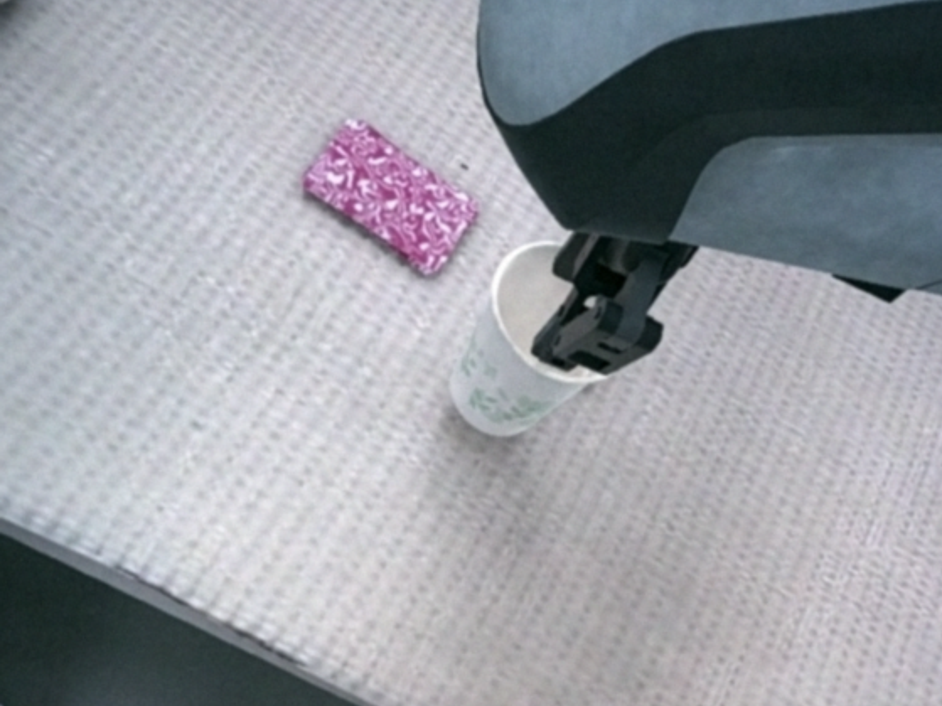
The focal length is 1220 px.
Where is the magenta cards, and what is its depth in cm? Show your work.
Location: (406, 221)
Edges: (324, 151), (458, 237)
Apparent size = √((458 − 324)² + (237 − 151)²) = 159 px
True size ≈ 8.6 cm
Distance from the camera = focal length × true size / apparent size = 1220 × 8.6 / 159 = 66.0 cm
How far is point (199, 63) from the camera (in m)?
0.672
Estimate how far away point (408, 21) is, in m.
0.737
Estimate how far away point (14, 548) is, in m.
1.201
